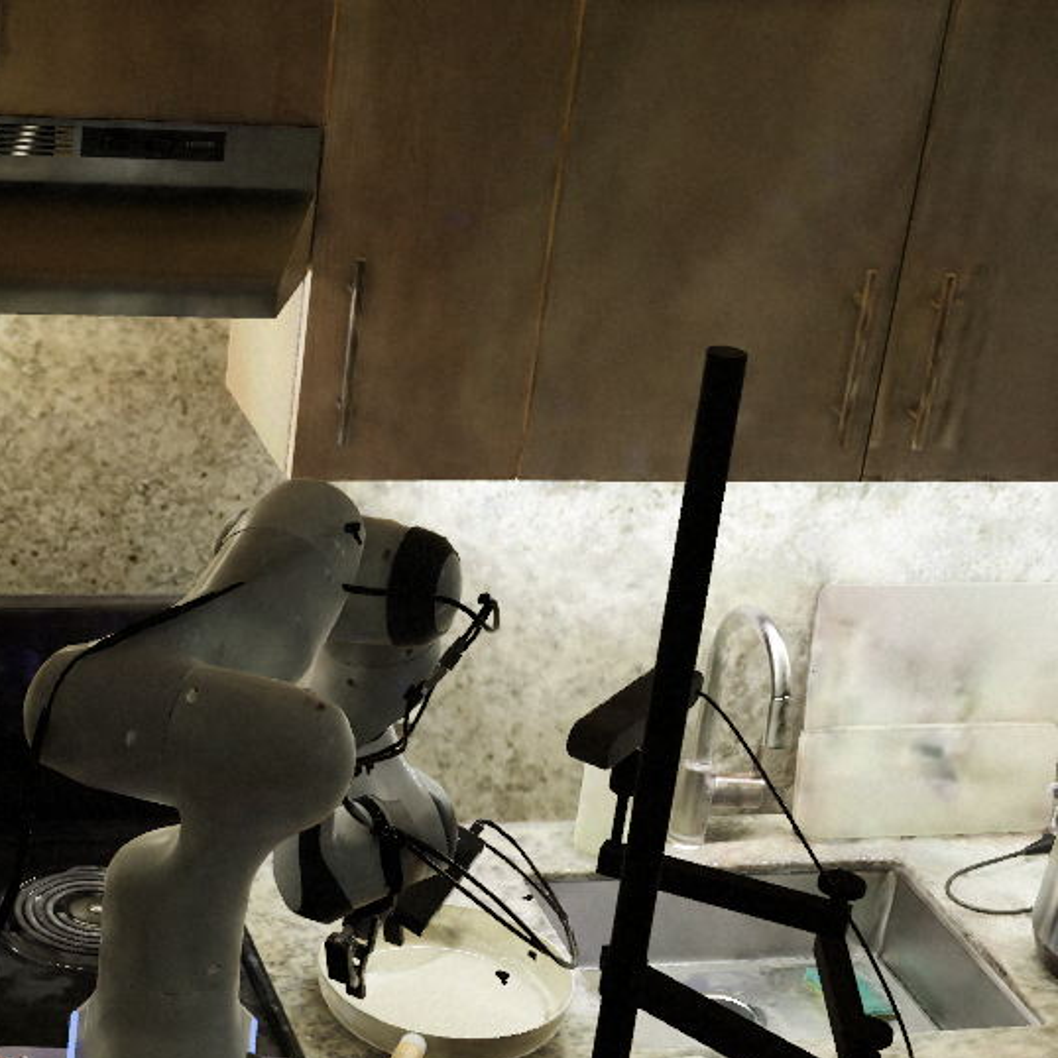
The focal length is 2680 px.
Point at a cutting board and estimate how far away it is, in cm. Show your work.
Pixel: (1009, 659)
Opposite edges: (927, 582), (930, 723)
Size in pixels = √((930 - 927)² + (723 - 582)²) = 141 px
Physical size ≈ 19.2 cm
Depth = focal length · physical size / size in pixels = 2680 · 19.2 / 141 = 364.9 cm
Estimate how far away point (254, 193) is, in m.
2.67
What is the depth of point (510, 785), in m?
3.40
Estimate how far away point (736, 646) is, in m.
3.40
